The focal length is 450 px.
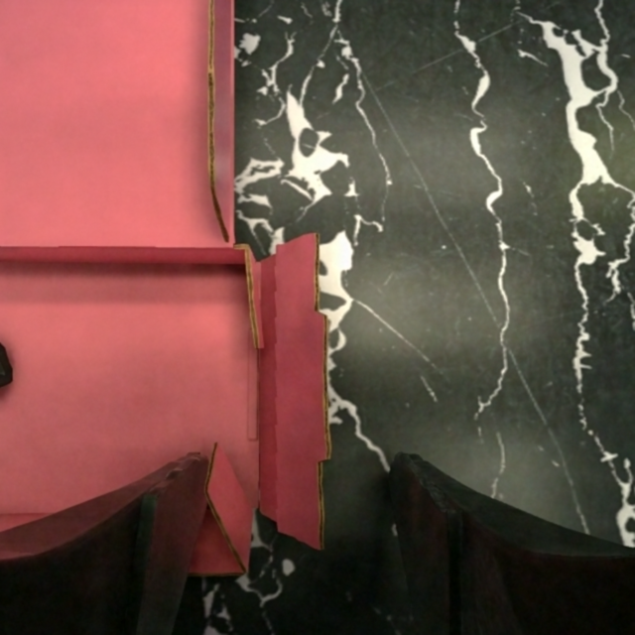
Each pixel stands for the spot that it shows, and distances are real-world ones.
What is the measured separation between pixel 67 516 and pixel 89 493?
7.0 cm

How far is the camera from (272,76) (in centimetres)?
15.8

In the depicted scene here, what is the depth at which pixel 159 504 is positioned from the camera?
0.09 metres

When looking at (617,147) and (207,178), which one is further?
(617,147)

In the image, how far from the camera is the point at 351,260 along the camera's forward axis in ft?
0.50

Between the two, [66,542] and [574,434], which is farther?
[574,434]

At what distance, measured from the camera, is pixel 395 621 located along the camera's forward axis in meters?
0.14

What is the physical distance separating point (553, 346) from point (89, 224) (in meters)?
0.15

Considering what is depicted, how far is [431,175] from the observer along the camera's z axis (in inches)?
6.14

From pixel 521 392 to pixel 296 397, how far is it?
81 millimetres

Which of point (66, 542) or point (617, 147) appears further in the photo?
point (617, 147)

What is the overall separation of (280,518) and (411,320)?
73 mm

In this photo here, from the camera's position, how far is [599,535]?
0.473 ft

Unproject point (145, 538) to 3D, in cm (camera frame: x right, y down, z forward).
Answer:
(-3.3, 4.3, 8.7)

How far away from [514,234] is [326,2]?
0.350 feet

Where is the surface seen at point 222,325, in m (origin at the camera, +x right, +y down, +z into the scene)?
(-0.030, 0.003, 0.144)

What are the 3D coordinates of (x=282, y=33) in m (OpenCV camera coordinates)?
(-0.012, -0.101, 0.160)

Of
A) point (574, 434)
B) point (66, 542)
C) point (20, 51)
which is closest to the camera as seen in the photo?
point (66, 542)

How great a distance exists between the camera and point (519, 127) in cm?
16.0

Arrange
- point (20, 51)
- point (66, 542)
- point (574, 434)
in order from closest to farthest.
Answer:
point (66, 542) → point (20, 51) → point (574, 434)

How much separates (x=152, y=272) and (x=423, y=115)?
10.7 centimetres

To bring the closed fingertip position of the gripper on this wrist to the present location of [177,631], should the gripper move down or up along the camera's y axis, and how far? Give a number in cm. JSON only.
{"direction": "down", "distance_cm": 5.9}

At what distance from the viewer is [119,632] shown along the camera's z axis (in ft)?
0.27

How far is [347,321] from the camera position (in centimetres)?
14.9

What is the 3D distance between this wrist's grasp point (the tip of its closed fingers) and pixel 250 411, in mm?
24

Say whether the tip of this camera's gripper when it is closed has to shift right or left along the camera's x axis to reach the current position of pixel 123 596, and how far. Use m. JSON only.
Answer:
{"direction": "left", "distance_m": 0.031}

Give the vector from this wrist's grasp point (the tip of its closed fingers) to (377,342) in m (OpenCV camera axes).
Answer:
(0.024, -0.027, 0.022)
